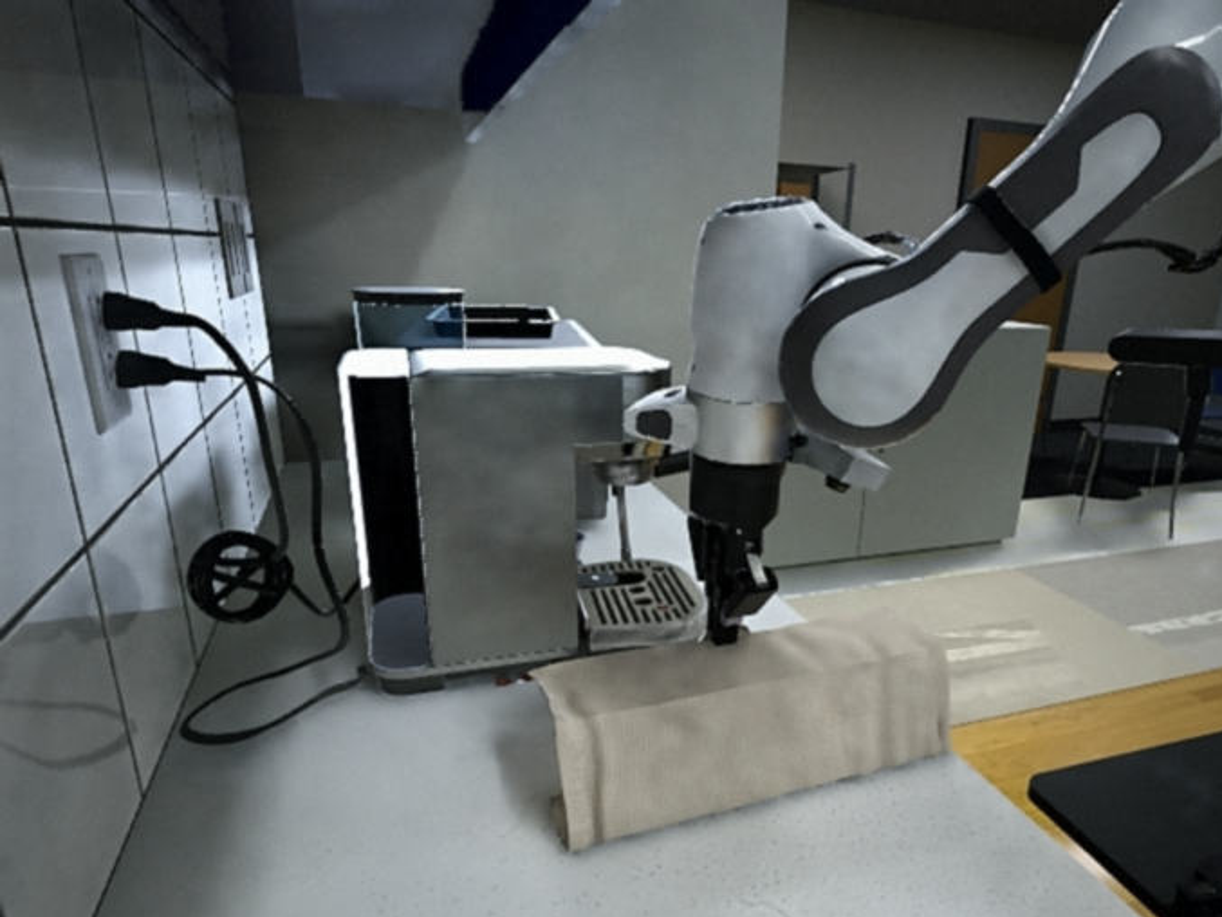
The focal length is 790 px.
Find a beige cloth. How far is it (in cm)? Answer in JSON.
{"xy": [791, 735], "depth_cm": 62.1}
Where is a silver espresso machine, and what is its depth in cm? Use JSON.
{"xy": [506, 421], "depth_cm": 68.4}
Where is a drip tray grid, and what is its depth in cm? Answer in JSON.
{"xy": [690, 587], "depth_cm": 87.8}
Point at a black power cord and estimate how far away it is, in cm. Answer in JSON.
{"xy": [204, 739], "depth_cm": 62.3}
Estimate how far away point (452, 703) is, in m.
0.73
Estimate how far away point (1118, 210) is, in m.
0.40
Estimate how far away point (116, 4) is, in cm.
69.5
